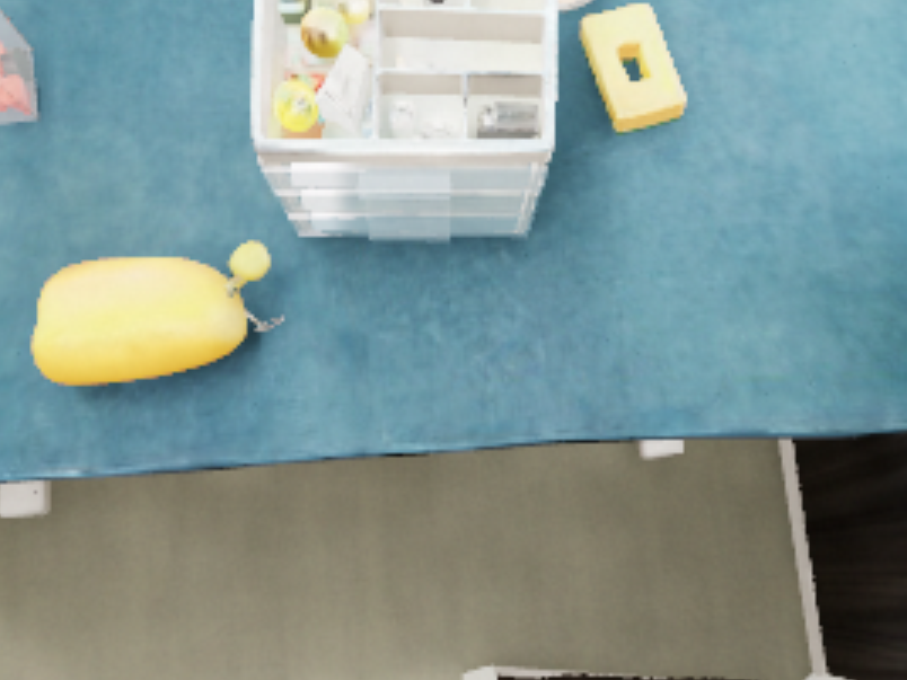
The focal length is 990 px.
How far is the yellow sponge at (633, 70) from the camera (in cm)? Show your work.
Physical size ≈ 12.0 cm
Opposite edges: (610, 10), (655, 128)
Size in the image = sqrt((655 - 610)^2 + (128 - 10)^2) = 126 px
Depth = focal length * physical size / size in the image = 990 * 12.0 / 126 = 94.3 cm
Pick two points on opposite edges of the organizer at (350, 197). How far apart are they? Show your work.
Physical size ≈ 21.1 cm
Opposite edges: (253, 77), (554, 84)
Size in the image = sqrt((554 - 253)^2 + (84 - 77)^2) = 301 px
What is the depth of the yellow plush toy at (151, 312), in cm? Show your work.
Physical size ≈ 9.8 cm
Opposite edges: (145, 257), (159, 375)
Size in the image = sqrt((159 - 145)^2 + (375 - 257)^2) = 119 px
Depth = focal length * physical size / size in the image = 990 * 9.8 / 119 = 81.5 cm
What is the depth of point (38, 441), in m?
0.84
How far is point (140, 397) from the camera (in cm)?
85.1
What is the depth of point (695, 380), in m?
0.88
